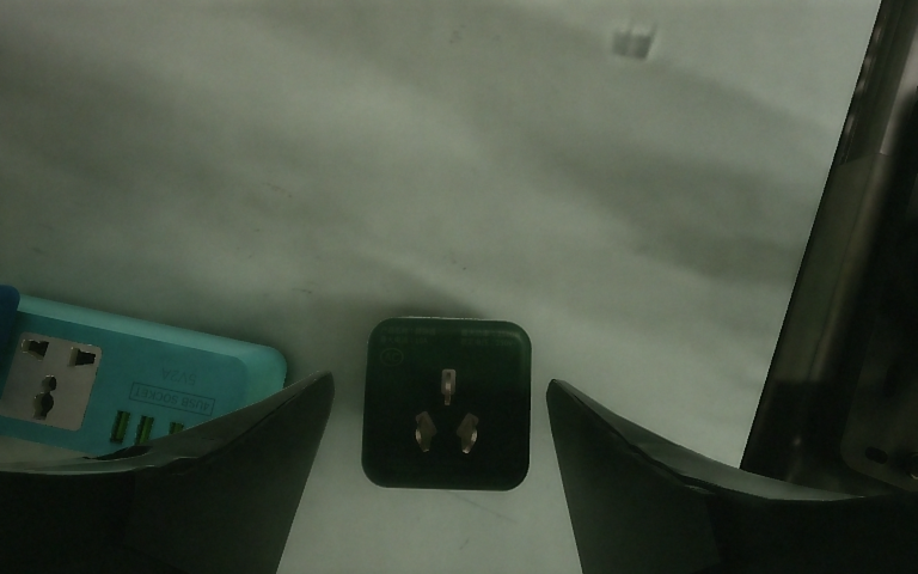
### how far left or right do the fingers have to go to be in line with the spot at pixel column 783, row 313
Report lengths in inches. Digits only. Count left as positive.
-6.7

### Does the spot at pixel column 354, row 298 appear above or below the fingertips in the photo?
Above.

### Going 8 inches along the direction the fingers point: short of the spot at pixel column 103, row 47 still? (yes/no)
No.

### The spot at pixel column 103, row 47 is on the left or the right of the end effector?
left

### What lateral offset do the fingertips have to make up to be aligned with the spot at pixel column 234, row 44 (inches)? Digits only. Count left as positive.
+4.4

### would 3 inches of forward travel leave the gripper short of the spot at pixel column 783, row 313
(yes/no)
No.

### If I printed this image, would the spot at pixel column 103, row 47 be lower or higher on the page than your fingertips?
Higher.

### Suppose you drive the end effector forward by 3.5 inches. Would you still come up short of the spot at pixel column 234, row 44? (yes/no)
Yes.

